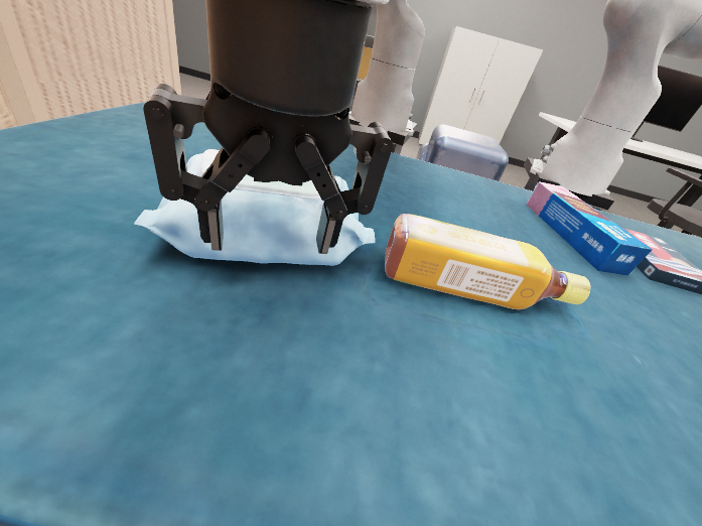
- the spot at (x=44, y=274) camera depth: 24.6 cm
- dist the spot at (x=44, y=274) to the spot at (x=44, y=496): 16.8 cm
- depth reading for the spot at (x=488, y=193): 62.4 cm
